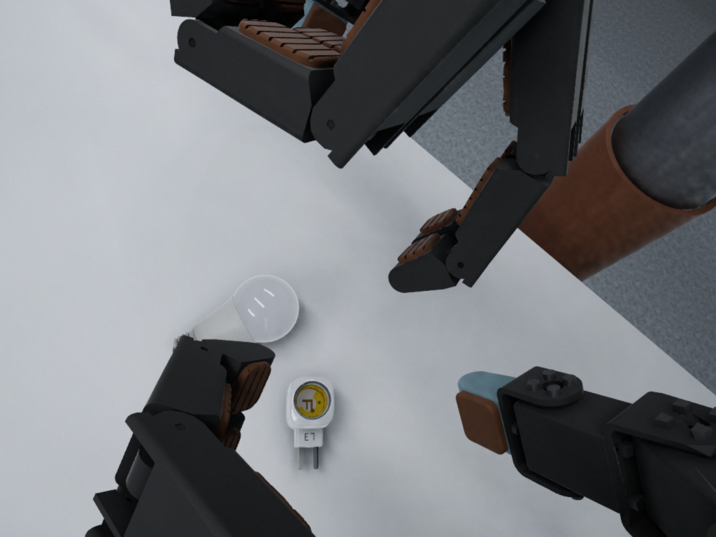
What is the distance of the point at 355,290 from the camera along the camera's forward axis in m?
0.488

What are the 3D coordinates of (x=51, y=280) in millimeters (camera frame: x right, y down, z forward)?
(-281, 11, 431)

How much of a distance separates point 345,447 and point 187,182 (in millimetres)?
312

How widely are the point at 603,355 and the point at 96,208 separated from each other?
0.554 meters

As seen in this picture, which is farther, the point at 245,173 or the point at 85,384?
the point at 245,173

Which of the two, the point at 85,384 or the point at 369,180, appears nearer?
the point at 85,384

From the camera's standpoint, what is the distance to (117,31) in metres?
0.551

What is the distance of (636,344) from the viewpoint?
0.532 meters

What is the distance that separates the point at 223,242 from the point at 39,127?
22.6 cm

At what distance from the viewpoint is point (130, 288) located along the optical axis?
44.2cm

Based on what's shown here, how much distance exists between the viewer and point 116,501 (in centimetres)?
9.7

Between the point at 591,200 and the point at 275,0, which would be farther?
the point at 591,200

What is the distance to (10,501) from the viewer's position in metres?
0.363

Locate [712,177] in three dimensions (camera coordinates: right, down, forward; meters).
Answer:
(0.361, -0.092, 0.478)

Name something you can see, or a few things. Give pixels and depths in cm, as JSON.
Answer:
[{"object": "white bulb socket", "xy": [310, 391], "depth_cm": 42.6}]

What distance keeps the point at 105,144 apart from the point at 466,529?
1.699ft

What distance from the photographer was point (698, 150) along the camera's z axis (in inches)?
18.18

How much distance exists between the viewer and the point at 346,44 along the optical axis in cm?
10.5
